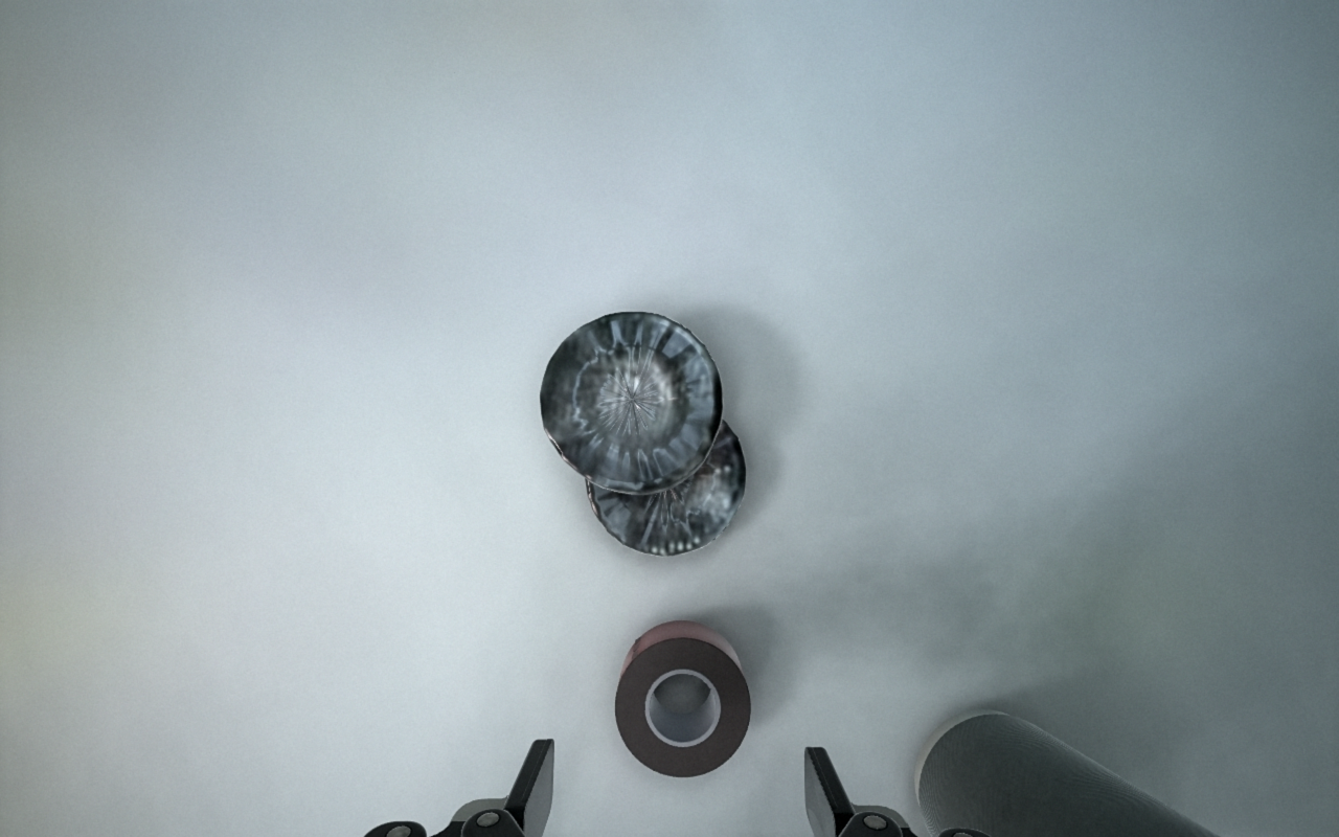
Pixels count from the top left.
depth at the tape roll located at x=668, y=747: 23 centimetres
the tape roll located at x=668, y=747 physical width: 5 centimetres
